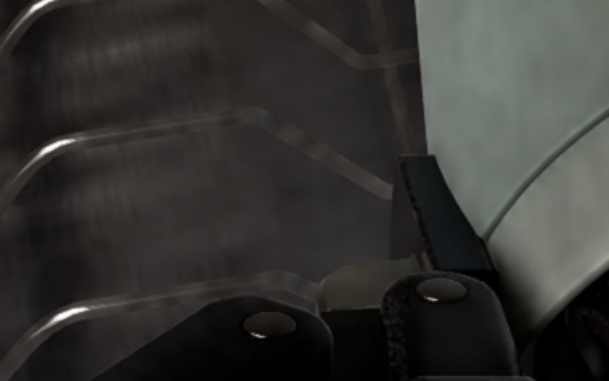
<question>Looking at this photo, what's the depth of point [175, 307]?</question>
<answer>0.252 m</answer>
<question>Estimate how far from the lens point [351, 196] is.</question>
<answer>0.263 m</answer>
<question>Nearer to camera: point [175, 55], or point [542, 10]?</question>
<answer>point [542, 10]</answer>
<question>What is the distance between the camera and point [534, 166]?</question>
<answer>0.136 m</answer>
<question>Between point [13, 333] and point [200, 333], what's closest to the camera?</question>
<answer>point [200, 333]</answer>
